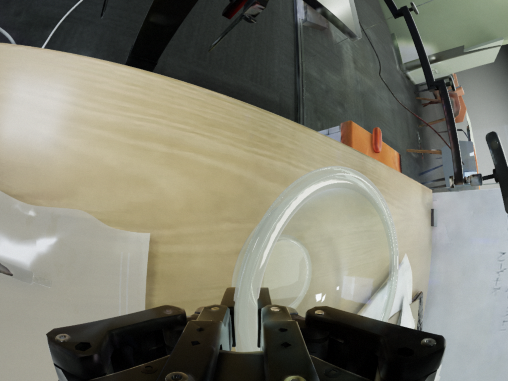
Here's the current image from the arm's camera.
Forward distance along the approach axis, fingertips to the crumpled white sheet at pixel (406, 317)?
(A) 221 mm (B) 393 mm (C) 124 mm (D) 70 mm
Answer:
A
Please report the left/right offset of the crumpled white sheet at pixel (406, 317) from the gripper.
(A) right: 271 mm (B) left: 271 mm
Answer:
A
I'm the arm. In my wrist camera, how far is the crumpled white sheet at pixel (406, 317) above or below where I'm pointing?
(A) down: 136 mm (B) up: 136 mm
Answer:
A
